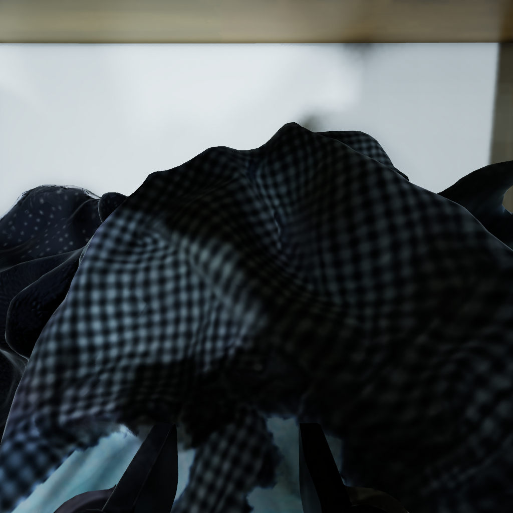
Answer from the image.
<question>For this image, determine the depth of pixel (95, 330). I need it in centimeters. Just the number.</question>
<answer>13.7</answer>
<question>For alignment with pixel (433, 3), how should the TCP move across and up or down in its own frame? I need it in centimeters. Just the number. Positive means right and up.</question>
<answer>[11.2, 21.3]</answer>
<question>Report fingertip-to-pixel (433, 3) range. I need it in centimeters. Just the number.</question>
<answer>25.6</answer>
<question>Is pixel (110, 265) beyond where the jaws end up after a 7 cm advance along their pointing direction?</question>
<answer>no</answer>
